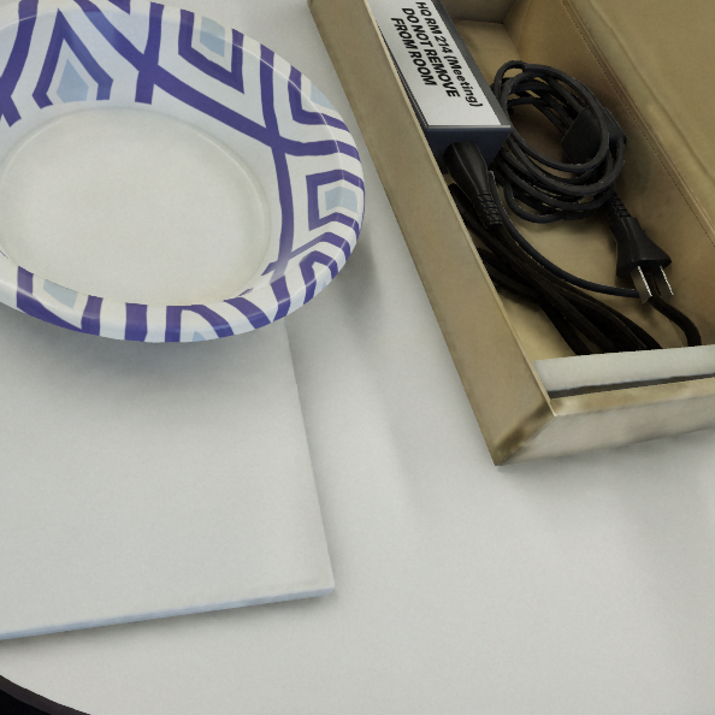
* **the black power cable at <606, 320> observed depth:** 317 millimeters.
* **the point at <332, 598> observed depth:** 238 millimeters.
* **the point at <432, 473> observed depth:** 273 millimeters.
* **the point at <516, 498> observed depth:** 279 millimeters.
* **the point at <22, 502> observed depth:** 214 millimeters.
* **the point at <397, 326> observed depth:** 302 millimeters.
* **the point at <166, 500> z-depth:** 228 millimeters.
